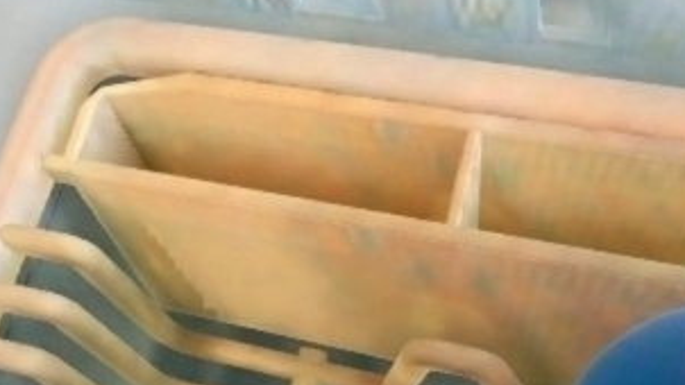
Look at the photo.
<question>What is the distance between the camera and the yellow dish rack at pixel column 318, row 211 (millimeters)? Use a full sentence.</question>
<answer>The depth at the yellow dish rack at pixel column 318, row 211 is 141 mm.</answer>
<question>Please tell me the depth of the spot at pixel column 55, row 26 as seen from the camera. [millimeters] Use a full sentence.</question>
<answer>Seen from the camera, the spot at pixel column 55, row 26 lies at a depth of 168 mm.</answer>
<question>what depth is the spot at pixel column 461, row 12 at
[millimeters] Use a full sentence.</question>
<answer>In camera coordinates, the spot at pixel column 461, row 12 has a depth of 153 mm.</answer>
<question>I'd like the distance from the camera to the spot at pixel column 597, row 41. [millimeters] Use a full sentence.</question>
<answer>The z-distance from the camera to the spot at pixel column 597, row 41 is 152 mm.</answer>
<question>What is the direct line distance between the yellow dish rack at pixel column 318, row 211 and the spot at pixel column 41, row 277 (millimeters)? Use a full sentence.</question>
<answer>In the real scene, the yellow dish rack at pixel column 318, row 211 and the spot at pixel column 41, row 277 are separated by 46 mm, point to point.</answer>
